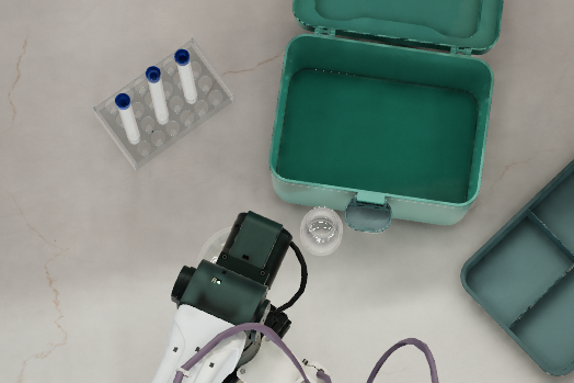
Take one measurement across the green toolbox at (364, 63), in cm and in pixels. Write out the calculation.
True size ≈ 21.6 cm
Edge pixels: (284, 52), (493, 82)
Apparent size = √((493 - 284)² + (82 - 52)²) = 211 px
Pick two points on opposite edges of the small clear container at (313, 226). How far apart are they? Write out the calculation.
True size ≈ 4.3 cm
Edge pixels: (300, 231), (342, 231)
Apparent size = 342 - 300 = 42 px
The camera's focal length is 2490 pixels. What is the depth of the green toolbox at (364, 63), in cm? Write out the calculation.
Depth = focal length · true size / apparent size = 2490 · 21.6 / 211 = 254.9 cm
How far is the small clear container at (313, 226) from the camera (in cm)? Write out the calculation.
Depth = focal length · true size / apparent size = 2490 · 4.3 / 42 = 254.9 cm
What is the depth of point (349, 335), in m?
2.58
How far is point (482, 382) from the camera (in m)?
2.57
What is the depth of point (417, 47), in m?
2.65
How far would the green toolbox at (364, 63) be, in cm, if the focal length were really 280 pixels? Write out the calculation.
Depth = focal length · true size / apparent size = 280 · 21.6 / 211 = 28.7 cm
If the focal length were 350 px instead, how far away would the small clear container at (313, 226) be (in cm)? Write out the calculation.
Depth = focal length · true size / apparent size = 350 · 4.3 / 42 = 35.8 cm
